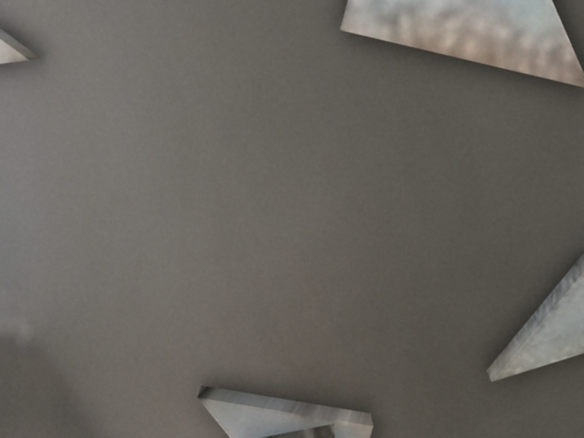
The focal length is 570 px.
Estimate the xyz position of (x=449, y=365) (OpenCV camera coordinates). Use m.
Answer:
(0.025, 0.023, 0.091)

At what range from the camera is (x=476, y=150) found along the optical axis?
78 millimetres

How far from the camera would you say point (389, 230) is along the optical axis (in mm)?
83

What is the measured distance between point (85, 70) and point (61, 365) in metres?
0.048

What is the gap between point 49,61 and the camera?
7.6 cm

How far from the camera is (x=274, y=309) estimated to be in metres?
0.089

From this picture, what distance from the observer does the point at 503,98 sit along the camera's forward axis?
0.245ft

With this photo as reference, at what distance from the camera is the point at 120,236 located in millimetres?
85

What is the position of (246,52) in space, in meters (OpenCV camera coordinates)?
(-0.006, -0.022, 0.075)

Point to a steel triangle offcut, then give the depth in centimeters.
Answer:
[243,413], 9.2 centimeters

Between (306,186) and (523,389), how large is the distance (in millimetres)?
49

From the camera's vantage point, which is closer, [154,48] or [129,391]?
[154,48]

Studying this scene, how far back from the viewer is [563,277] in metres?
0.084

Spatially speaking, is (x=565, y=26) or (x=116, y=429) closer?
(x=565, y=26)

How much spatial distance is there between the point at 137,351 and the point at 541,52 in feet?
0.240

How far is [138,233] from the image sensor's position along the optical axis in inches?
3.33

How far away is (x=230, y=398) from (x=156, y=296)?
21 mm
